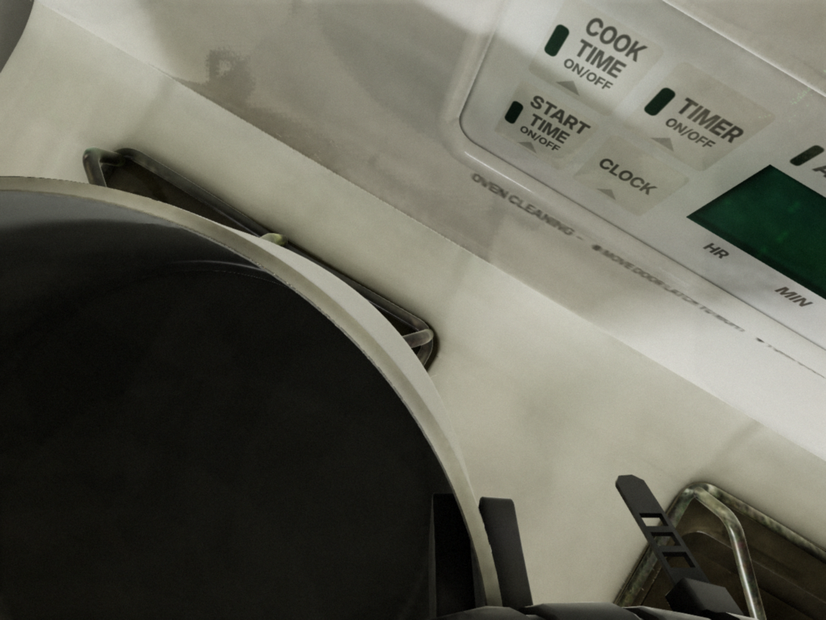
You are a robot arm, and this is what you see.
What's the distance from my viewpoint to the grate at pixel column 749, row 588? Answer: Around 0.273 m.
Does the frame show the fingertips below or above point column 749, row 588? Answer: Above.
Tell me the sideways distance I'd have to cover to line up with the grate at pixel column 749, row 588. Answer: 0.165 m to the right.
